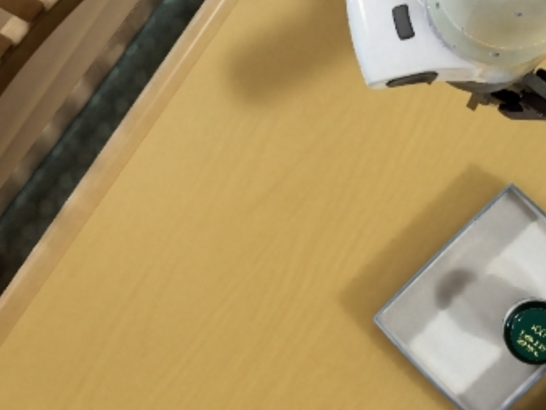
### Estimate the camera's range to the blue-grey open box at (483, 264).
181 cm

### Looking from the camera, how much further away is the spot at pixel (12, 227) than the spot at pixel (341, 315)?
35 cm

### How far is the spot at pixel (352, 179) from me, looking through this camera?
182 cm

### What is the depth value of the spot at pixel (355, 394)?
182 cm

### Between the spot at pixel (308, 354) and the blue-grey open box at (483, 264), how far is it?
16 cm

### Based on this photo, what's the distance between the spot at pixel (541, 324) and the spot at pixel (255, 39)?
34 cm

